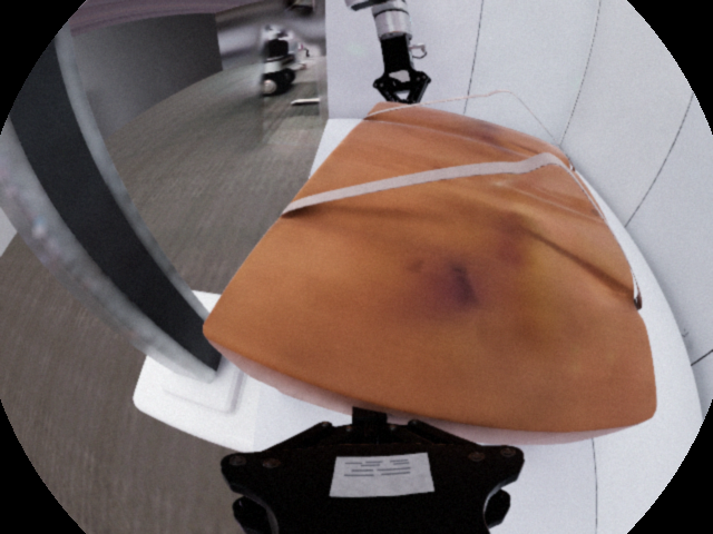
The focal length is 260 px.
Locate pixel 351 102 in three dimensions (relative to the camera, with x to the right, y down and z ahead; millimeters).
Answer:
(-14, -467, 644)

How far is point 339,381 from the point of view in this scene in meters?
0.100

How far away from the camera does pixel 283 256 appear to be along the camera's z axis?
0.452ft

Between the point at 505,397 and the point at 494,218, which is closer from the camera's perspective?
the point at 505,397

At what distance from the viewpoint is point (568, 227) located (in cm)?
16.6

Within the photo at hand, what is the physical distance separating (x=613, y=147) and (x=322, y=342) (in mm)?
866

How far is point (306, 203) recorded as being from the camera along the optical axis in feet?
0.506

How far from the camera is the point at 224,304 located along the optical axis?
0.393 ft

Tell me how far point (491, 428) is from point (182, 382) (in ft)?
2.595

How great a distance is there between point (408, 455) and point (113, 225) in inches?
18.10

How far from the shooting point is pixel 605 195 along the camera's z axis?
1.588 ft

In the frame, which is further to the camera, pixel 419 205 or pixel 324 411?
pixel 324 411

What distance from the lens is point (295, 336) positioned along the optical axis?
110 mm

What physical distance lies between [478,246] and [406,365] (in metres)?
0.088

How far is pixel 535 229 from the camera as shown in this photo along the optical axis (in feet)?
0.533

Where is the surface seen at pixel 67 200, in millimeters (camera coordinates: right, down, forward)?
(-377, -86, 181)

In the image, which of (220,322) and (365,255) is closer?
(220,322)

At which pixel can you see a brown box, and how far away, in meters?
[427, 274], 0.131 meters
